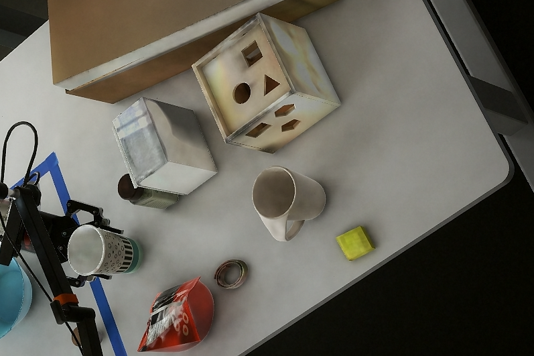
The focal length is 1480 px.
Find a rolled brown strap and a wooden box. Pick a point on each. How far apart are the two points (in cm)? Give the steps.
Rolled brown strap: at (242, 265), depth ~ 238.0 cm
Wooden box: at (316, 89), depth ~ 228.3 cm
Offset across the image ~ 30.1 cm
Depth offset = 238.0 - 228.3 = 9.7 cm
Straight-line distance = sqrt(offset across the image**2 + depth offset**2) = sqrt(30.1**2 + 9.7**2) = 31.6 cm
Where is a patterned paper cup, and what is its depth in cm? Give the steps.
Position in the image: (93, 255)
Opposite edges: (67, 250), (142, 250)
Size in pixels = 142 - 67 = 75 px
Physical size ~ 13.2 cm
Distance from the camera = focal length * physical size / size in pixels = 1480 * 13.2 / 75 = 260.5 cm
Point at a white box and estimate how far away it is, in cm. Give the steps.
Position in the image: (180, 165)
Opposite edges: (142, 96), (182, 195)
Size in pixels = sqrt((182 - 142)**2 + (195 - 96)**2) = 107 px
Physical size ~ 18.6 cm
Distance from the camera = focal length * physical size / size in pixels = 1480 * 18.6 / 107 = 257.3 cm
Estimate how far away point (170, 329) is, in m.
2.367
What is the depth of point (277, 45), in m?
2.267
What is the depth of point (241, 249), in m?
2.401
